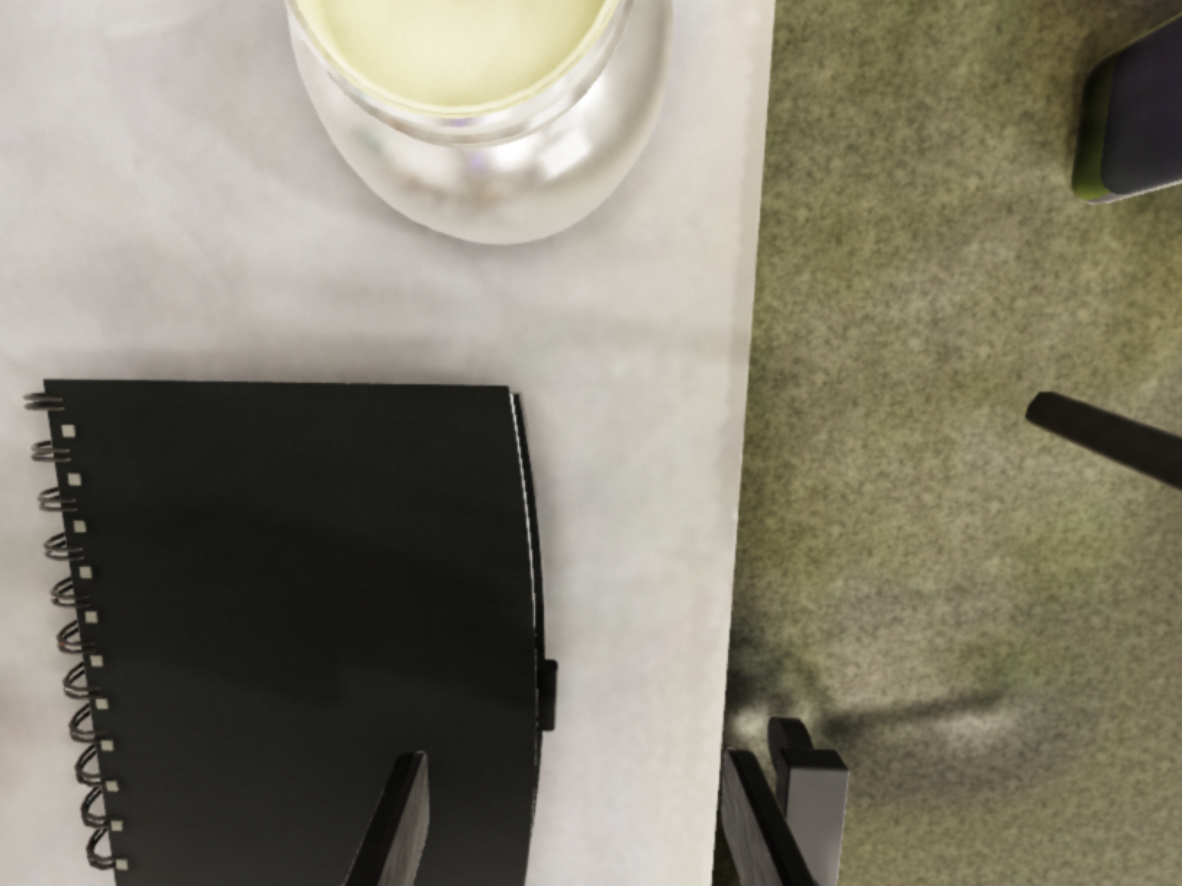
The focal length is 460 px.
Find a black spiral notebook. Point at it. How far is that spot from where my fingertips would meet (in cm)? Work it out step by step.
Where the fingertips would meet: at (574, 755), depth ≈ 11.9 cm
Black spiral notebook: at (228, 770), depth ≈ 14.2 cm
Forward = object depth - fingertip depth = 14.2 - 11.9 = 2.3 cm
Right of the fingertips ≈ -10.5 cm
Down from the fingertips ≈ 2.1 cm
Distance = √(forward² + right² + down²) = √(2.3² + (-10.5)² + 2.1²) = 11.0 cm
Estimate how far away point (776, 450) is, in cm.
59.4
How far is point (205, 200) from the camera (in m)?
0.144
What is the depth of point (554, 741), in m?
0.162
